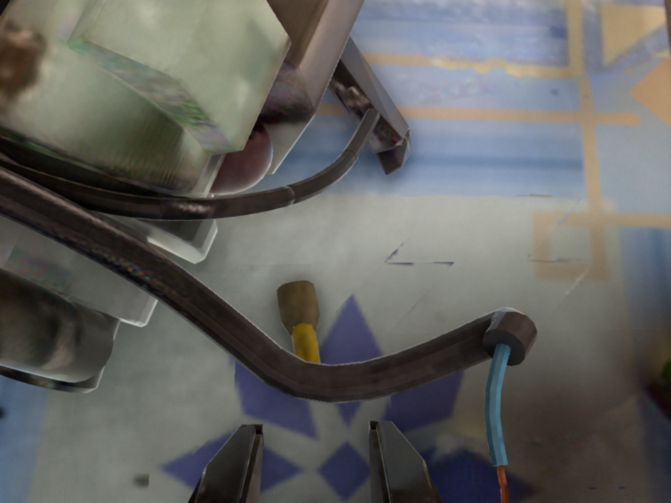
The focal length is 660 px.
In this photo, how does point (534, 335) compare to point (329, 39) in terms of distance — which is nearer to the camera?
point (534, 335)

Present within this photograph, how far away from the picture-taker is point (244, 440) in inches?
5.19

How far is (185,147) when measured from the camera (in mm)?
118

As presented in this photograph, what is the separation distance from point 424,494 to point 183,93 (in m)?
0.08

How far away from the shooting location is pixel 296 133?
0.15 m

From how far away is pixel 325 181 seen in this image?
5.42 inches

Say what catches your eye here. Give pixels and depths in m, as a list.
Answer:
- black cable [221, 319]: 0.107 m

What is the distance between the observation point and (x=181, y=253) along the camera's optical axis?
0.16 meters

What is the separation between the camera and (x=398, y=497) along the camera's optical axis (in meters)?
0.11

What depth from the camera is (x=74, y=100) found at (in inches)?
4.13

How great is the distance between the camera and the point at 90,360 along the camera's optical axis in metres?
0.12

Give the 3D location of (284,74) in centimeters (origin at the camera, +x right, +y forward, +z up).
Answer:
(-1.0, 13.2, 3.6)

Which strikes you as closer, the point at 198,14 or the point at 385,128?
the point at 198,14

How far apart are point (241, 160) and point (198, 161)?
0.02 meters

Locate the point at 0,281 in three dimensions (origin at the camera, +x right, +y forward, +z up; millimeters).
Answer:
(-53, 104, -5)

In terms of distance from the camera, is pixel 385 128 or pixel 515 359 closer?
pixel 515 359

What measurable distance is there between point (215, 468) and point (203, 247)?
4.7cm

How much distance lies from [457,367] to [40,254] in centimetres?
7.5
